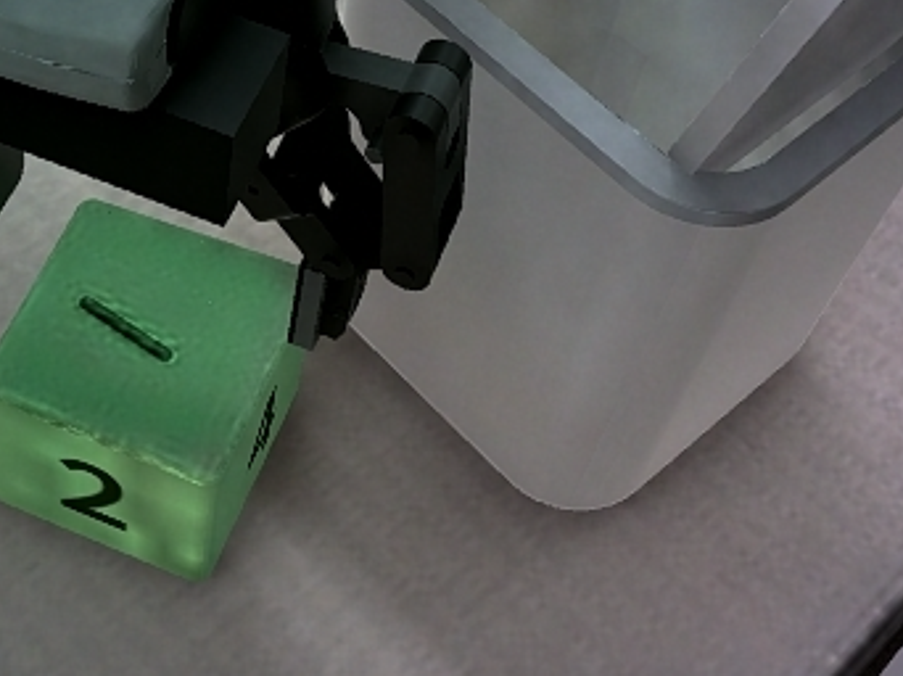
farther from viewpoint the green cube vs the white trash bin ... the green cube
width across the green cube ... 8.6 centimeters
